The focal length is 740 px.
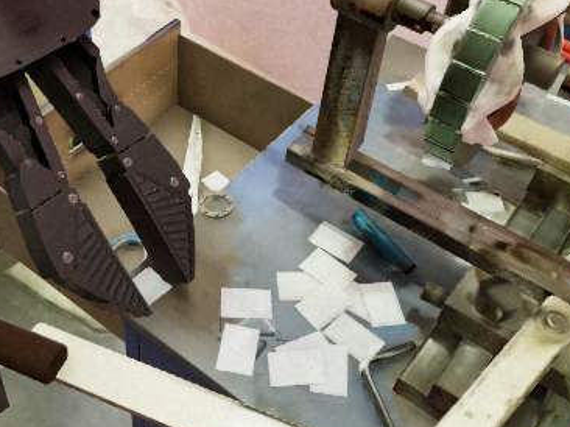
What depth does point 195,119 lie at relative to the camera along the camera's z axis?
2.177 feet

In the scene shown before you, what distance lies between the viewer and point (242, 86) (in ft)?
2.031

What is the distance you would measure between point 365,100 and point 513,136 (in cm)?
10.3

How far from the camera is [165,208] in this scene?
14.46 inches

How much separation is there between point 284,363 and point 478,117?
0.157 m

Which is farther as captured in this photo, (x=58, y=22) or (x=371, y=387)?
(x=371, y=387)

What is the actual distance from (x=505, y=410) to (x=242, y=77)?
373 millimetres

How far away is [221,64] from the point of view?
0.617 metres

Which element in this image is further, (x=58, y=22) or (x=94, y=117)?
(x=94, y=117)

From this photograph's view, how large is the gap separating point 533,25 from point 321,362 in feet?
0.610

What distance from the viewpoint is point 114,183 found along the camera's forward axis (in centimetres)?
36.9

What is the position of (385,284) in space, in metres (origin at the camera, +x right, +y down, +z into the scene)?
(0.053, 0.038, 0.413)

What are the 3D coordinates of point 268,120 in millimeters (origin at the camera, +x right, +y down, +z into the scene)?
(-15, -79, 626)

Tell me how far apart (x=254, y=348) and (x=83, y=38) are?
0.177m

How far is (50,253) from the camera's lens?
0.328m

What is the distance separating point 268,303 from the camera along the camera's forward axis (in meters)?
0.397

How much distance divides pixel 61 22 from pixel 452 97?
0.569ft

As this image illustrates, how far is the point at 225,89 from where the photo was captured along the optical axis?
0.634 m

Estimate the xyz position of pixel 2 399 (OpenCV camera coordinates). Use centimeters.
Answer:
(-10.2, 6.7, 25.8)

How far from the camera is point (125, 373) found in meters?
0.336
